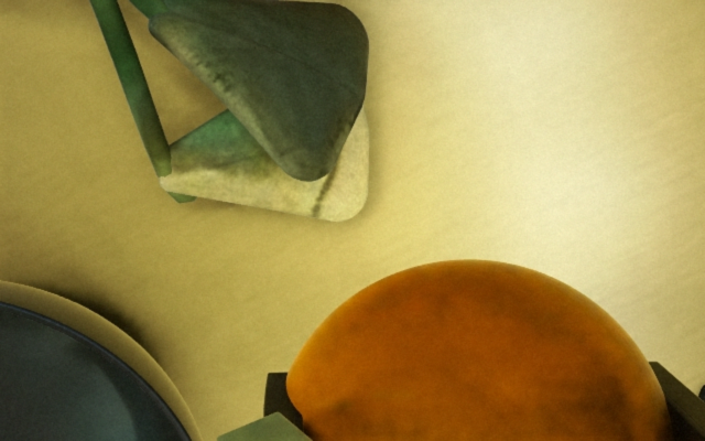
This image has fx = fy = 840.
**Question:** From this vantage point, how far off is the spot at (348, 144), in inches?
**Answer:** I'd say 11.7 in.

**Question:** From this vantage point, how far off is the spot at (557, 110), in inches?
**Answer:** I'd say 12.4 in.

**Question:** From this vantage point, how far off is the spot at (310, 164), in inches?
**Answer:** I'd say 10.2 in.

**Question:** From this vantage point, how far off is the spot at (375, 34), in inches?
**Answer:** I'd say 11.9 in.

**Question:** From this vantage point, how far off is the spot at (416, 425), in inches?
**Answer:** I'd say 5.0 in.

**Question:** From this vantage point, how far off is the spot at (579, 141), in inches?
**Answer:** I'd say 12.5 in.

